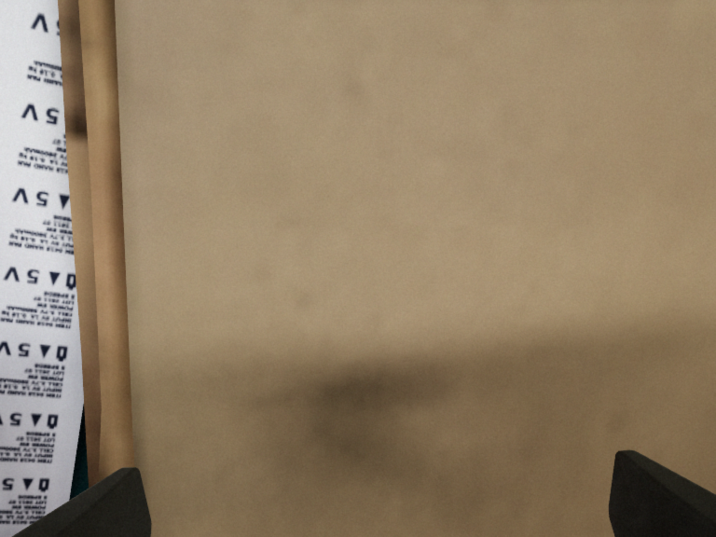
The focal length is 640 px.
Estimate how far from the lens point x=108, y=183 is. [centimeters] I'd say 12.8 cm.
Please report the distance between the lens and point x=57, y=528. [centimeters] Estimated at 8.4 cm.
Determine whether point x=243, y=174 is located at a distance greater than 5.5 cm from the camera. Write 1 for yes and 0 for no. 1
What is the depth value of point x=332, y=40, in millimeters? The depth is 127 mm.
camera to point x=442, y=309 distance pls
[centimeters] It's roughly 15.3 cm from the lens.
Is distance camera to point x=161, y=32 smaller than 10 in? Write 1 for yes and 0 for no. 1
